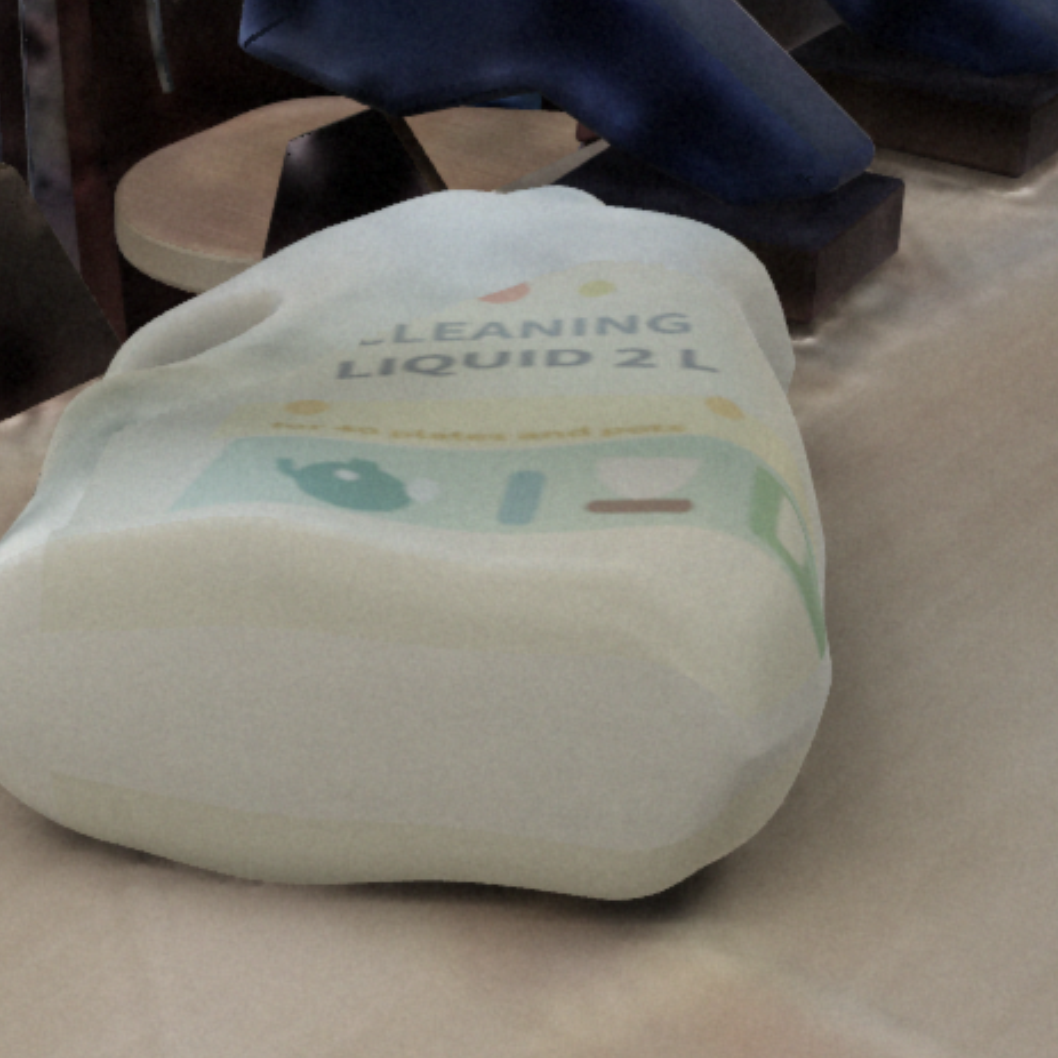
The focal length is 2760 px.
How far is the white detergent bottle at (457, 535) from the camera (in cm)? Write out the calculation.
Actual size ≈ 5.8 cm
Endpoints: (20, 514), (824, 554)
Apparent size = √((824 - 20)² + (554 - 514)²) = 805 px
Distance = focal length × actual size / apparent size = 2760 × 5.8 / 805 = 19.9 cm
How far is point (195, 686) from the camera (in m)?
0.20
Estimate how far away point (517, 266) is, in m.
0.23
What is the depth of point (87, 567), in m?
0.20
